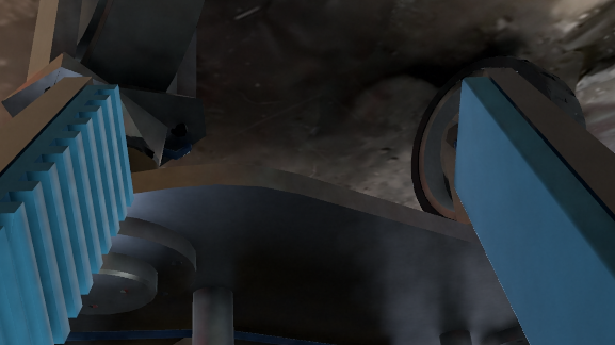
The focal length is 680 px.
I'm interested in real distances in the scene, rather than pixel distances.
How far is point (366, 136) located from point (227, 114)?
152 mm

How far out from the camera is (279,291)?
382 mm

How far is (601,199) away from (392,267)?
318 mm

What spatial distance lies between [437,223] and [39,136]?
0.929 feet

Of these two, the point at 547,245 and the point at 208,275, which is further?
the point at 208,275

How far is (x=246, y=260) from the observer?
342 mm

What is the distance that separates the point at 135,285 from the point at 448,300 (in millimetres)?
200

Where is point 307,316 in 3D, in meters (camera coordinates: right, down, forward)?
(0.000, 0.090, 0.424)

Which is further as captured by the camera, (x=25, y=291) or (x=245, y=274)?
(x=245, y=274)

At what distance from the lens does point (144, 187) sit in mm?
276

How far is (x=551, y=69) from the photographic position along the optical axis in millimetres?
646

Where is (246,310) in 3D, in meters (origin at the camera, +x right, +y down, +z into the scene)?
(-0.036, 0.082, 0.405)

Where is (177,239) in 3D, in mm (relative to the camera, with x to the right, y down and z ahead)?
(-59, 30, 308)

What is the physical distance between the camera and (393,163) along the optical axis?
77.2cm

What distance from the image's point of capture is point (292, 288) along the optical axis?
1.246 ft

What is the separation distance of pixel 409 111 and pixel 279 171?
16.51 inches

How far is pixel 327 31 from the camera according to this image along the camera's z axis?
0.576 m

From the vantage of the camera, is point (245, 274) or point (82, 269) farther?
point (245, 274)

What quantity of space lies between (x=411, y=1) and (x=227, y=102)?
20.2cm

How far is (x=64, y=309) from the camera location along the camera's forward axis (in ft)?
0.211

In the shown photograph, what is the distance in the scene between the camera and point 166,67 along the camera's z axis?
358mm
